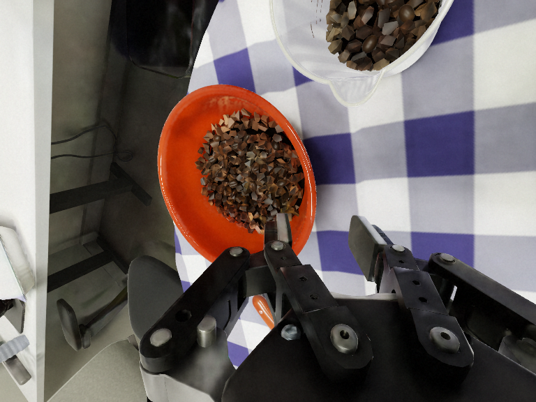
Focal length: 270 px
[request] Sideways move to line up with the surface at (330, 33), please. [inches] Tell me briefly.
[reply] 0.3 inches right.
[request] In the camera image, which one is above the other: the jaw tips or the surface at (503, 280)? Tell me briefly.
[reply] The jaw tips appear above the surface at (503, 280) in the camera image.
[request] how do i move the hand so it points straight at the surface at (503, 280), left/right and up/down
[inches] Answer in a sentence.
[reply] 5.5 inches right and 1.9 inches down should do it.
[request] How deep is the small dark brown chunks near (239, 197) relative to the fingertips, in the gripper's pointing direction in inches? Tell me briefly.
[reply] Approximately 4.0 inches.
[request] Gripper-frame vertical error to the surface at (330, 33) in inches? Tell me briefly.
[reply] Looks like 4.5 inches up.
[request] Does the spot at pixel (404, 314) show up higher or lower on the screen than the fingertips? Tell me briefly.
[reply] The spot at pixel (404, 314) is lower in the image.
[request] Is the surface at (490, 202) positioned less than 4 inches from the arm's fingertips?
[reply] No
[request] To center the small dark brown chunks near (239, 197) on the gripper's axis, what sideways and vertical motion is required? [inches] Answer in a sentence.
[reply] Aligning the claw with the small dark brown chunks near (239, 197) in the tool frame takes 2.3 inches left and 0.7 inches down.
